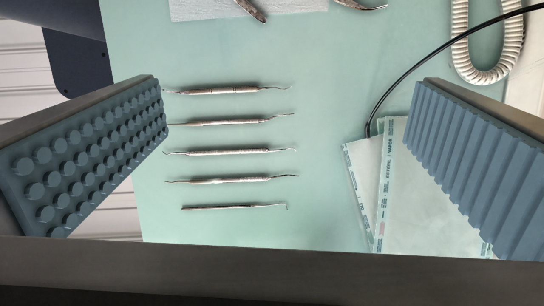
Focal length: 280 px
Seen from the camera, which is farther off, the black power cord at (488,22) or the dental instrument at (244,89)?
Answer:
the dental instrument
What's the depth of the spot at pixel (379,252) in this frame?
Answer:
37.7 centimetres
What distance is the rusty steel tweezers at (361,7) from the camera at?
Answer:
32.6 centimetres
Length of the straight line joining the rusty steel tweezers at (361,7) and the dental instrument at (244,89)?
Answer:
16.6 centimetres
